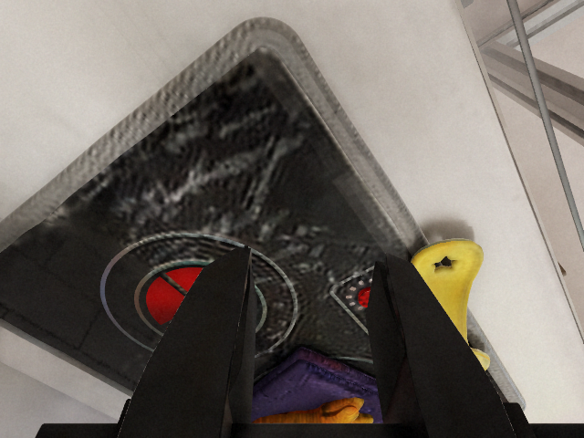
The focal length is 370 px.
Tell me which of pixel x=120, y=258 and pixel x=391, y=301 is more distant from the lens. My answer is pixel x=120, y=258.
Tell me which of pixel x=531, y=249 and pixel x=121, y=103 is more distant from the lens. My answer is pixel x=531, y=249.
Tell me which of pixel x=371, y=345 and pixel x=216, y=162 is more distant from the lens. My answer is pixel x=216, y=162.
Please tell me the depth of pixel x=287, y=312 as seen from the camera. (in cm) About 17 cm.
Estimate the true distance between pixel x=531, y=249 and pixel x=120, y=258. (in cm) roughly 18 cm
